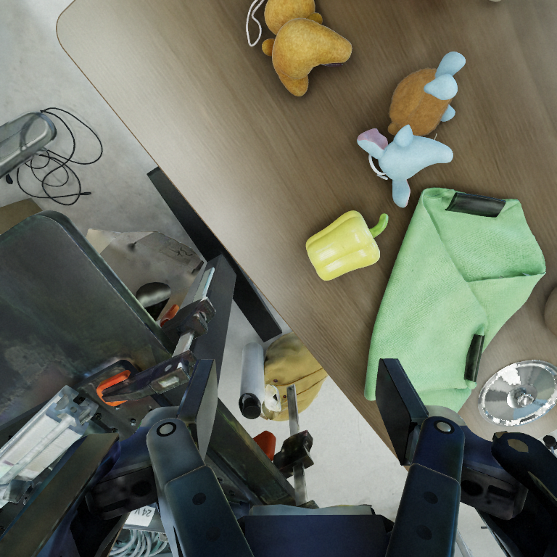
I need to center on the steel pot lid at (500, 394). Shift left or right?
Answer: Right.
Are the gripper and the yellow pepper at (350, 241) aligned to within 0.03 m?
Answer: No.
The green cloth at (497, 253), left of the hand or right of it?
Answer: Right.
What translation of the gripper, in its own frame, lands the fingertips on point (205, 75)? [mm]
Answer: Left: 64 mm / up: 144 mm / forward: 176 mm.
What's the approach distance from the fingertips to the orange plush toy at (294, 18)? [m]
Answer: 0.147 m.
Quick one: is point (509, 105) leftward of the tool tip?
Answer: No.
